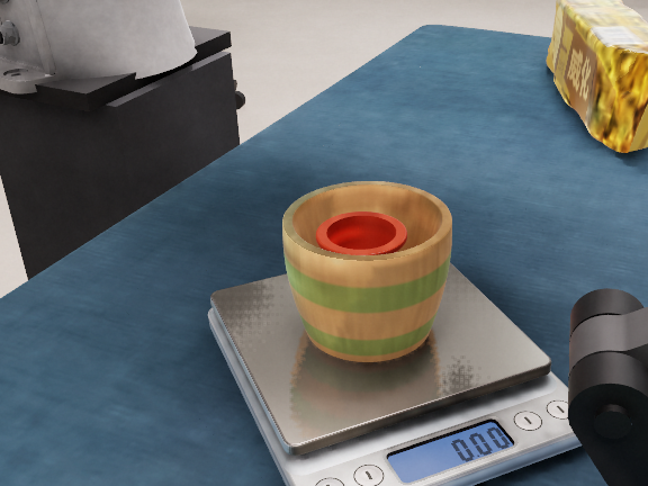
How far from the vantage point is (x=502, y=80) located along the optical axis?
0.59m

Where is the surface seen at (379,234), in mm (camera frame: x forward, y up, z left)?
(291, 3, -20)

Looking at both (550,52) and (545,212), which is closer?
(545,212)

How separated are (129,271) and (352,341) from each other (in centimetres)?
14.4

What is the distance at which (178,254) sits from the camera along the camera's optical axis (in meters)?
0.39

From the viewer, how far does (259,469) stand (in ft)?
0.88

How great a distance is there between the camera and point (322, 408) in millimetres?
264

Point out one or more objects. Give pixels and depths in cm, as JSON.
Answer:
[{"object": "small cup", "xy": [377, 308], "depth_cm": 26.5}, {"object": "golden snack package", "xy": [603, 53], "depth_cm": 46.6}]

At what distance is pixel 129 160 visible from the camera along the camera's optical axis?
60.1 cm

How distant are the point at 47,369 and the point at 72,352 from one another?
0.040 feet

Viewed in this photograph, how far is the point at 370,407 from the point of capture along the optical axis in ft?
0.86

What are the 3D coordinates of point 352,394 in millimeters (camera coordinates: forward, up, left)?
(270, -50, -10)

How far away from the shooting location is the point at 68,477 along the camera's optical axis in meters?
0.27

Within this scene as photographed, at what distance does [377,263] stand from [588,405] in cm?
14.8

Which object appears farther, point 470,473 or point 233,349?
point 233,349

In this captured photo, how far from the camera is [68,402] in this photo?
0.987 ft

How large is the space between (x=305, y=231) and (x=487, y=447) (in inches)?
3.86

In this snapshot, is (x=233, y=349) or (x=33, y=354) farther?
(x=33, y=354)
